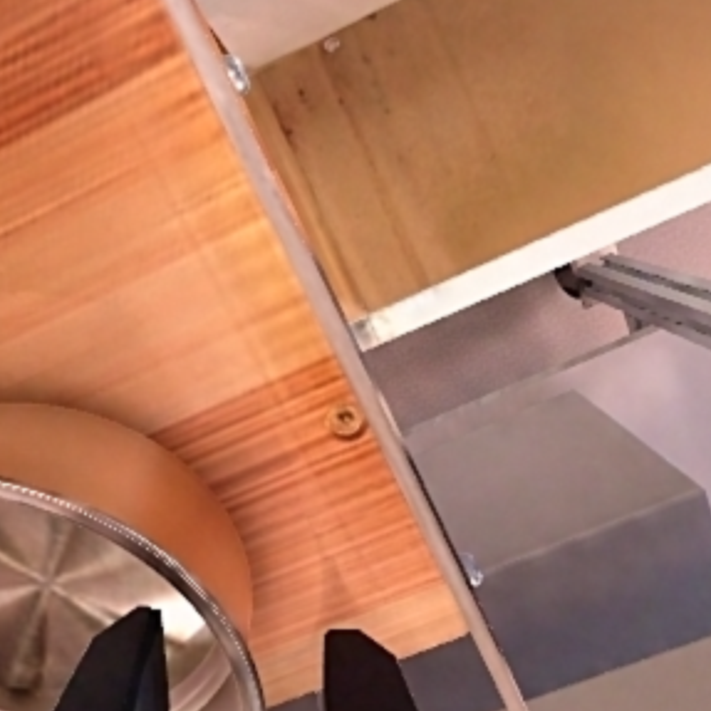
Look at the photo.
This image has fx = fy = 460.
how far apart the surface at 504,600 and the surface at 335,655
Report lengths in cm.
33.5 centimetres

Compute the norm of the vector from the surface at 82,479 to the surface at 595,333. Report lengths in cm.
72.6 centimetres

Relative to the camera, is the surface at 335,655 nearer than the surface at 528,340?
Yes

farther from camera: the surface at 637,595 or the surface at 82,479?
The surface at 637,595

